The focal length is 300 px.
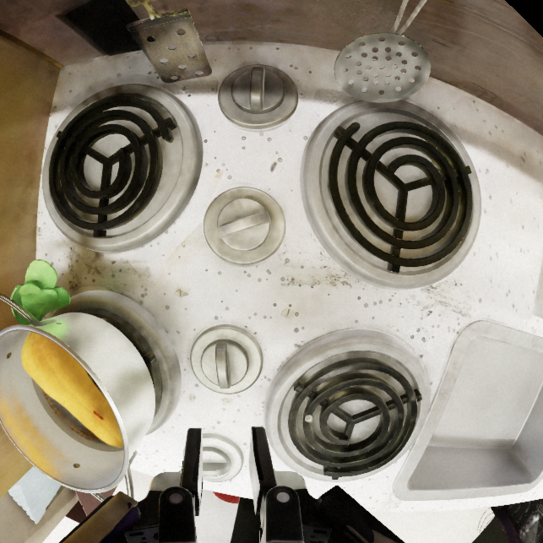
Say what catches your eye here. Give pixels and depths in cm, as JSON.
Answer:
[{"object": "hanging utensil", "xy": [371, 95], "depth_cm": 13.6}, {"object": "hob knob", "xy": [226, 361], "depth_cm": 19.1}, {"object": "silver pot", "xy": [19, 416], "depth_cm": 15.7}]

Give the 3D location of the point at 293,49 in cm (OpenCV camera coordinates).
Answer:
(2.4, -16.6, 18.7)

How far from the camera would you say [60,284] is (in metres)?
0.208

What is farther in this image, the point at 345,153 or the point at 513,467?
the point at 513,467

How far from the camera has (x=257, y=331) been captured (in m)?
0.208

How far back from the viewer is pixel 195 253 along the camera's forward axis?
20.3 cm

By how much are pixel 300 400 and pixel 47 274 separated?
0.184 metres

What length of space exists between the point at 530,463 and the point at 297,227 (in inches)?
16.52

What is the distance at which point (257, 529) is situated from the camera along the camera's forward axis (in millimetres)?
427

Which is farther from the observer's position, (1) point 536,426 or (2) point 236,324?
(1) point 536,426

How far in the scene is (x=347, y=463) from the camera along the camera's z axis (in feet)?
0.650

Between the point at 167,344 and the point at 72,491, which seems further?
the point at 72,491

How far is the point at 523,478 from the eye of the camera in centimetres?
22.6

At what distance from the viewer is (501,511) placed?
713 millimetres

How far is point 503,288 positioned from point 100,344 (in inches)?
11.67

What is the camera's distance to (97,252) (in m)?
0.205

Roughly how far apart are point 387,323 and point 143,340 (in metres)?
0.178

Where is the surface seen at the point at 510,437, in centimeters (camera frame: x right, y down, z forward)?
(34.1, 19.3, 28.1)
